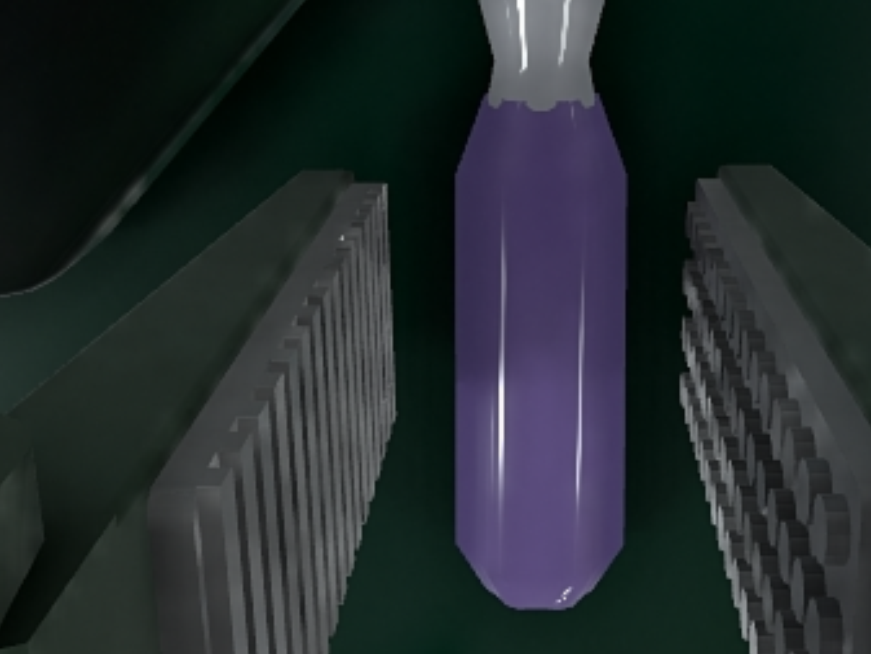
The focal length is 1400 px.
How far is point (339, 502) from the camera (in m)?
0.094
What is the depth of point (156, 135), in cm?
11.6
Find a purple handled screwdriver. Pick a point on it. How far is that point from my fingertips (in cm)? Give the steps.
Where the fingertips would meet: pixel (535, 305), depth ≈ 12.3 cm
Purple handled screwdriver: pixel (549, 479), depth ≈ 12.7 cm
Forward = object depth - fingertip depth = 12.7 - 12.3 = 0.4 cm
Right of the fingertips ≈ 0.1 cm
Down from the fingertips ≈ 1.6 cm
Distance = sqrt(forward^2 + right^2 + down^2) = sqrt(0.4^2 + 0.1^2 + 1.6^2) = 1.7 cm
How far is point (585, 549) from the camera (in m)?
0.129
